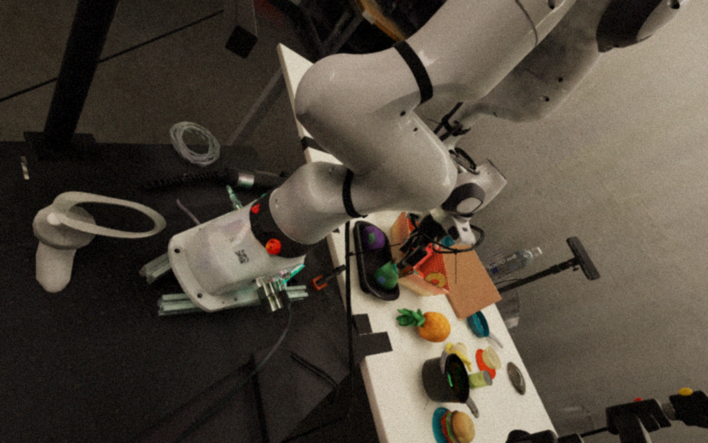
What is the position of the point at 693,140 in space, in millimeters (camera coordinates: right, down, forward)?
(1474, -353, 1386)

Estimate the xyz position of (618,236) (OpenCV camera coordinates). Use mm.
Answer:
(1254, 71, 1513)

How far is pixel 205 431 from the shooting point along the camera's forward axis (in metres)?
0.466

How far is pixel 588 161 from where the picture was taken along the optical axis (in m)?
1.627

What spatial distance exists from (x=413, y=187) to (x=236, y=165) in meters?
0.520

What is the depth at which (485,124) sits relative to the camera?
1.993 meters

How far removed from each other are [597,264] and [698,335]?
1.432ft

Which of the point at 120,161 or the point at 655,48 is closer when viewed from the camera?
the point at 120,161

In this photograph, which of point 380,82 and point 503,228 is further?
point 503,228

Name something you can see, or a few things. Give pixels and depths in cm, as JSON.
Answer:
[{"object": "black pot", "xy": [431, 375], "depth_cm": 81.7}, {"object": "toy burger", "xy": [456, 426], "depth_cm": 77.6}, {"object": "teal pan", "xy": [479, 322], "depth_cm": 124.2}, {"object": "lid", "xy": [514, 379], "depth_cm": 117.7}, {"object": "pineapple plushie", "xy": [439, 329], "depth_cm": 89.7}]

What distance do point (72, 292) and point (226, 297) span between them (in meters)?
0.196

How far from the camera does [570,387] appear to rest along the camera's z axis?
1616 mm

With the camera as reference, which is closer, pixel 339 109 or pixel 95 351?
pixel 339 109

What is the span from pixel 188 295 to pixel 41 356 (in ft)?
0.549

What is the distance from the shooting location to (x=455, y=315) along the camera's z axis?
114.8 cm

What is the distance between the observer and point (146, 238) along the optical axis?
533 millimetres

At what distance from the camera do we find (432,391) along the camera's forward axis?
808 mm

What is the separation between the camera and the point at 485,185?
2.233 ft
